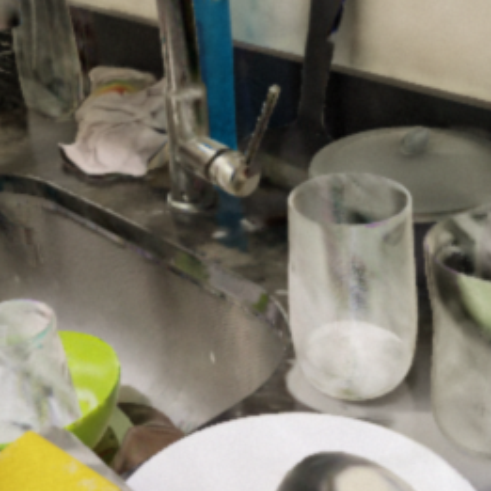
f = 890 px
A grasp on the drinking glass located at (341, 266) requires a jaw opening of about 6.9 cm.
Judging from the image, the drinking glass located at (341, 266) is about 12.9 cm long.
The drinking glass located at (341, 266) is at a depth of 46.2 cm.
